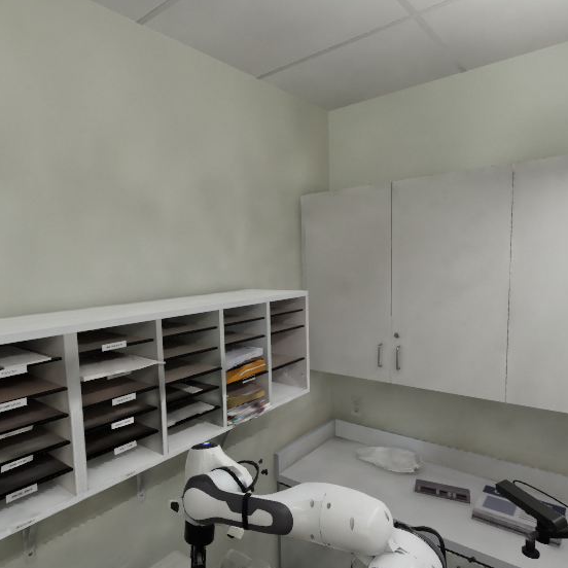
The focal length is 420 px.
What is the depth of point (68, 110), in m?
1.242
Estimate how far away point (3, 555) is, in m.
1.161
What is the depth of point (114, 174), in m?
1.366
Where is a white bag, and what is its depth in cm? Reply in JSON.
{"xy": [385, 458], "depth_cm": 211.3}
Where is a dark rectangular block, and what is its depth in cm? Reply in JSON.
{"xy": [452, 493], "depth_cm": 184.0}
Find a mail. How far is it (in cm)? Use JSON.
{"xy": [109, 365], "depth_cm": 107.6}
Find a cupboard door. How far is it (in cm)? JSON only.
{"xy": [433, 253], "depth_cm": 175.7}
